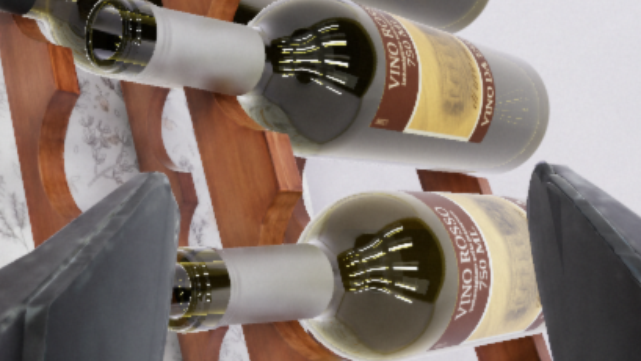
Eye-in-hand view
Next, the distance between the surface at x=171, y=284 and the green wine bottle @ x=401, y=305.
[A] 103 millimetres
[B] 213 millimetres
[C] 440 millimetres
[D] 50 millimetres
Answer:
B
Next, the distance between the surface at x=441, y=66 and the surface at x=455, y=357.
[A] 410 millimetres
[B] 91 millimetres
[C] 193 millimetres
[D] 43 millimetres
Answer:
A
Next, the distance between the surface at x=511, y=244 and the surface at x=226, y=229.
[A] 133 millimetres
[B] 78 millimetres
Answer:
A
